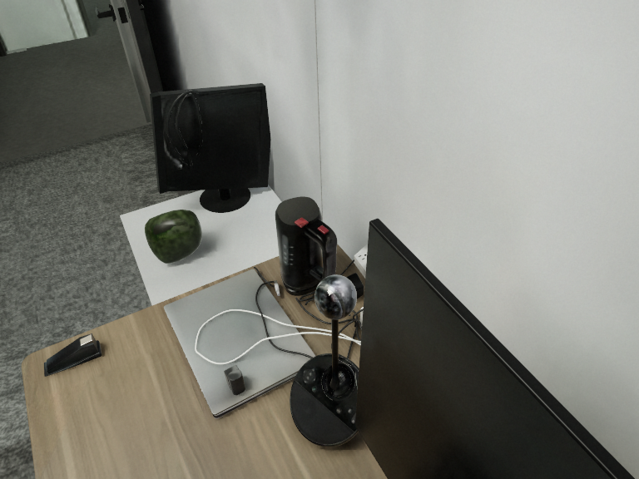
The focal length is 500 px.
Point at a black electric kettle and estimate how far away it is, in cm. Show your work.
Location: (299, 265)
Edge pixels: (303, 196), (312, 291)
Size in the image = sqrt((312 - 303)^2 + (291 - 196)^2) = 95 px
Real size ≈ 22.1 cm
Depth = focal length * real size / size in the image = 500 * 22.1 / 95 = 116.3 cm
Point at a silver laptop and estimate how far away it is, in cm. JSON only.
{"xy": [264, 373], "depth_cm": 96.2}
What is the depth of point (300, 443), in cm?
87.5
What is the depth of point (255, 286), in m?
1.14
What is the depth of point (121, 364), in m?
1.01
